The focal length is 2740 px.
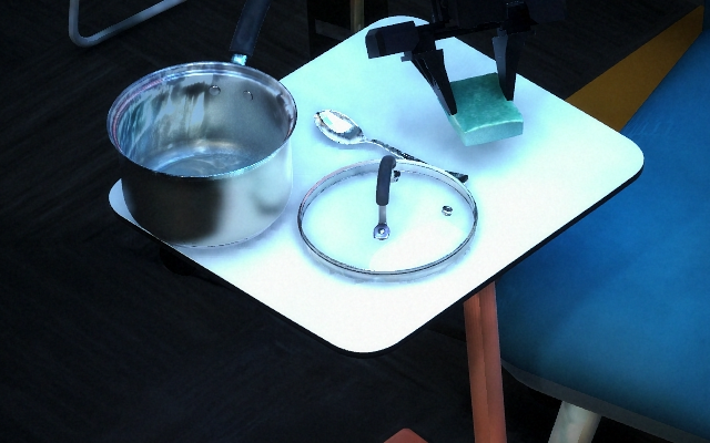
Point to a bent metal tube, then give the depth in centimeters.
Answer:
(95,38), 382.4 centimeters

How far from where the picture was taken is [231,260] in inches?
98.94

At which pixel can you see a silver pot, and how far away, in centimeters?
[194,188], 246.5 centimeters

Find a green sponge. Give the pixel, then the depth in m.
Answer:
[492, 112], 2.582 m

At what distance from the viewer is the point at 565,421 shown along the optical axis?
2881 millimetres

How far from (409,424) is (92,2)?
0.99m

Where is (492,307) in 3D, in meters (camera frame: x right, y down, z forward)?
(0.129, 0.081, 2.577)

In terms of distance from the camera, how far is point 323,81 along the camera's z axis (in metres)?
2.72

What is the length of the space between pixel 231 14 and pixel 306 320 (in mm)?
1499

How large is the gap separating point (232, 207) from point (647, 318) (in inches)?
18.39

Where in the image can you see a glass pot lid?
[354,209]

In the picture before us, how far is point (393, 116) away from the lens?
8.769 feet

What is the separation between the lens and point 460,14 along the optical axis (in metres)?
2.52

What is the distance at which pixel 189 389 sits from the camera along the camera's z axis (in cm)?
328.8

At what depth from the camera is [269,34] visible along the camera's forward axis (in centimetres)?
384.9

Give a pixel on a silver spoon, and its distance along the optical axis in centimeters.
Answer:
(326, 119), 265.4 centimeters

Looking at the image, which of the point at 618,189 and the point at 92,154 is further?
the point at 92,154

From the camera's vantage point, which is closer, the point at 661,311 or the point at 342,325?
the point at 342,325

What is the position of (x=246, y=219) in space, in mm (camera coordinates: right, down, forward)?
(-99, -2, 2501)

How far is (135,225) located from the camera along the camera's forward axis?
8.395ft

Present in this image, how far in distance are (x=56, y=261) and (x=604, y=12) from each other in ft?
2.95

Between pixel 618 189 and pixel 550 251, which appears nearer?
pixel 618 189
